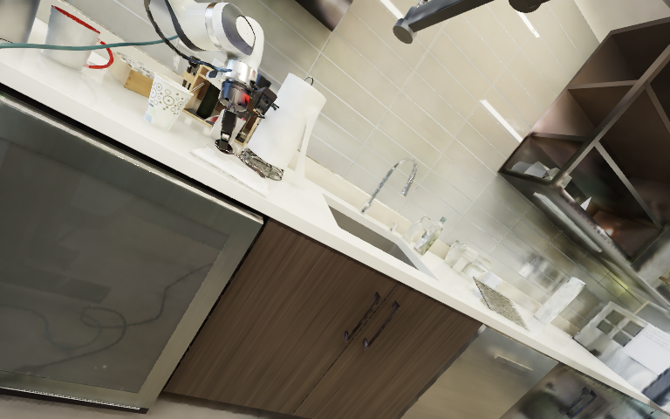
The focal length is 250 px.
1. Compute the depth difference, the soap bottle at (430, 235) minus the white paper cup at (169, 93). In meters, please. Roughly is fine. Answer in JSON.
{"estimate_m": 0.67}
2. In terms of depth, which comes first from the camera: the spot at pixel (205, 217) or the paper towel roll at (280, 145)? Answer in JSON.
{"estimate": "spot at pixel (205, 217)"}
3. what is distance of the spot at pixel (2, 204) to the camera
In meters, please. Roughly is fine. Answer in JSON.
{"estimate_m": 0.51}
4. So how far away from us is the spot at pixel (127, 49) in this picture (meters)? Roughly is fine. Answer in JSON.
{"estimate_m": 0.95}
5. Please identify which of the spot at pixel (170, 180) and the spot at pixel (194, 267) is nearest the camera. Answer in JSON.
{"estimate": "spot at pixel (170, 180)"}
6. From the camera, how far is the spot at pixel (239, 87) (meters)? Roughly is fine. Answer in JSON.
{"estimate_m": 0.67}
